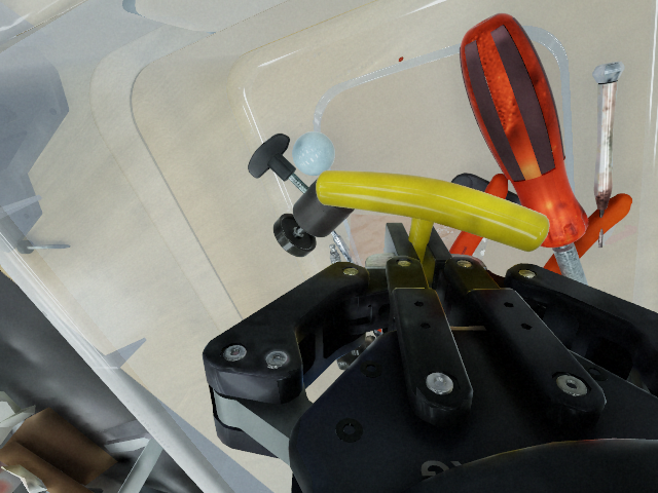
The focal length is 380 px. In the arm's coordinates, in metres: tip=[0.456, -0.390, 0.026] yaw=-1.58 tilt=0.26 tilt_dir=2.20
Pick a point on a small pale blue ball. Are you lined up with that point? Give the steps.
Small pale blue ball: at (312, 159)
Spot straight below the gripper: (414, 182)
Error right in the picture ≈ -0.055 m
Error up in the picture ≈ 0.018 m
Picture right, in the arm's axes = (cos(yaw), sin(yaw)) = (cos(-1.58), sin(-1.58)) = (-0.009, -1.000)
Picture up, in the arm's axes = (-sin(yaw), cos(yaw)) = (1.000, -0.009)
Move = error right × picture right + error up × picture up = -0.055 × (-0.009, -1.000) + 0.018 × (1.000, -0.009) = (0.018, 0.055) m
New position = tip + move = (0.456, -0.390) + (0.018, 0.055) = (0.474, -0.335) m
Distance to move = √(0.018² + 0.055²) = 0.058 m
Lined up (within 0.02 m)? 0.058 ≥ 0.02, so no
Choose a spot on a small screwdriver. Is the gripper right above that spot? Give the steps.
Small screwdriver: at (601, 188)
Spot straight below the gripper: (414, 182)
Error right in the picture ≈ 0.090 m
Error up in the picture ≈ 0.014 m
Picture right, in the arm's axes = (cos(yaw), sin(yaw)) = (cos(-1.58), sin(-1.58)) = (-0.009, -1.000)
Picture up, in the arm's axes = (-sin(yaw), cos(yaw)) = (1.000, -0.009)
Move = error right × picture right + error up × picture up = 0.090 × (-0.009, -1.000) + 0.014 × (1.000, -0.009) = (0.013, -0.090) m
New position = tip + move = (0.456, -0.390) + (0.013, -0.090) = (0.469, -0.480) m
Distance to move = √(0.013² + (-0.090)²) = 0.091 m
Lined up (within 0.02 m)? 0.091 ≥ 0.02, so no
